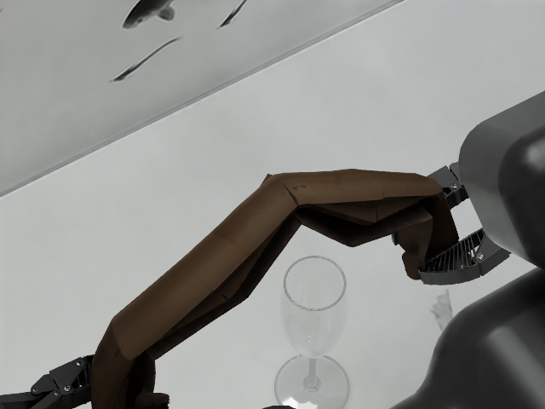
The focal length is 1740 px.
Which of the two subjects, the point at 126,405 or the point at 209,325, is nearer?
the point at 126,405

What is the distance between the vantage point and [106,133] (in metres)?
1.832

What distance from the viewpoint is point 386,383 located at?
5.565 feet

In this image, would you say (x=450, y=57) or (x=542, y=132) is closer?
(x=542, y=132)

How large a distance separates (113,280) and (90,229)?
0.065 metres

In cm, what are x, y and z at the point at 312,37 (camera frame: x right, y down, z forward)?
(4.3, -18.2, 190.7)

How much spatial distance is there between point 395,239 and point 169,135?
1.567 ft

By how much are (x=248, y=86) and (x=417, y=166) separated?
0.205 m

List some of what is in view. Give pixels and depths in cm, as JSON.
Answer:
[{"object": "brown cloth", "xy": [358, 196], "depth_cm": 124.7}, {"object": "clear wine glass", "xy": [324, 313], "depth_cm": 150.3}]

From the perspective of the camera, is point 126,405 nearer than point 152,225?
Yes

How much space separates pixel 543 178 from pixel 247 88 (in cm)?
104.4

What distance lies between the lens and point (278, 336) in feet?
5.654

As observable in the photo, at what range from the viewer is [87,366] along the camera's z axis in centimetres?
135.8

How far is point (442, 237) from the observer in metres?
1.395

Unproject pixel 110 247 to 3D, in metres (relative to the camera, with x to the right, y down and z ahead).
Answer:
(-0.165, 0.044, 1.776)

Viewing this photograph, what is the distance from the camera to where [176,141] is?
6.042 feet

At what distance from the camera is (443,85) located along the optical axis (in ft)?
6.156

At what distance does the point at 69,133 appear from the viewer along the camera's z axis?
179.7cm
